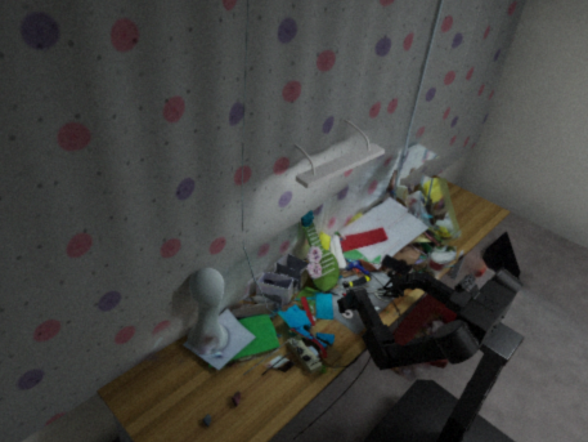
- the white board at x=393, y=210 camera range: 283 centimetres
- direct distance the white board at x=393, y=210–the compartment organizer at x=278, y=291: 95 centimetres
- the spot at x=393, y=123 camera distance: 263 centimetres
- Euclidean the spot at x=124, y=298–the green ukulele shaped craft at x=317, y=266: 96 centimetres
- depth reading for the green ukulele shaped craft at x=317, y=266: 236 centimetres
- measured depth of the compartment organizer at x=278, y=291: 229 centimetres
